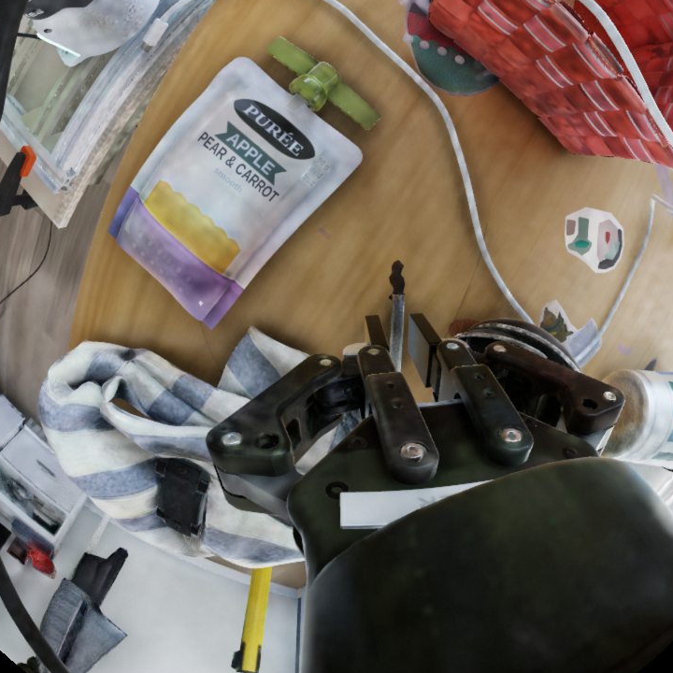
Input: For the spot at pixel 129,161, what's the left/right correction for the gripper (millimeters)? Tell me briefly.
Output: Something like 142mm to the left.
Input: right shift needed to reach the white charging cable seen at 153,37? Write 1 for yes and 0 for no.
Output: 0
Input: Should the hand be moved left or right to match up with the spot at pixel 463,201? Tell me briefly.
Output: Looks like right.
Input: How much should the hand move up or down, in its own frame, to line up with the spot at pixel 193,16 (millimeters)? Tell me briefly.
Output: Shift 312mm up.
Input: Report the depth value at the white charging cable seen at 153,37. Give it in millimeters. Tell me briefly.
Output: 127mm from the camera.
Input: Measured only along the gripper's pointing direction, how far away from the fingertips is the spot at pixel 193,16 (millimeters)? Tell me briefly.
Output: About 233mm.
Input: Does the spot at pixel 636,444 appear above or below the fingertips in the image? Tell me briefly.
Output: The spot at pixel 636,444 appears below the fingertips in the image.
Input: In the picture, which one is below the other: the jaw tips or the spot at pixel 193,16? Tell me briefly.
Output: In the picture, the jaw tips are below the spot at pixel 193,16.
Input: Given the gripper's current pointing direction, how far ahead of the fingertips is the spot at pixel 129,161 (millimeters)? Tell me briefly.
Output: It's 9mm.
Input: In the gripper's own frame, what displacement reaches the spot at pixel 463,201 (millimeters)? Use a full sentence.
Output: It's 37mm to the right, 67mm up and 13mm forward in the gripper's frame.
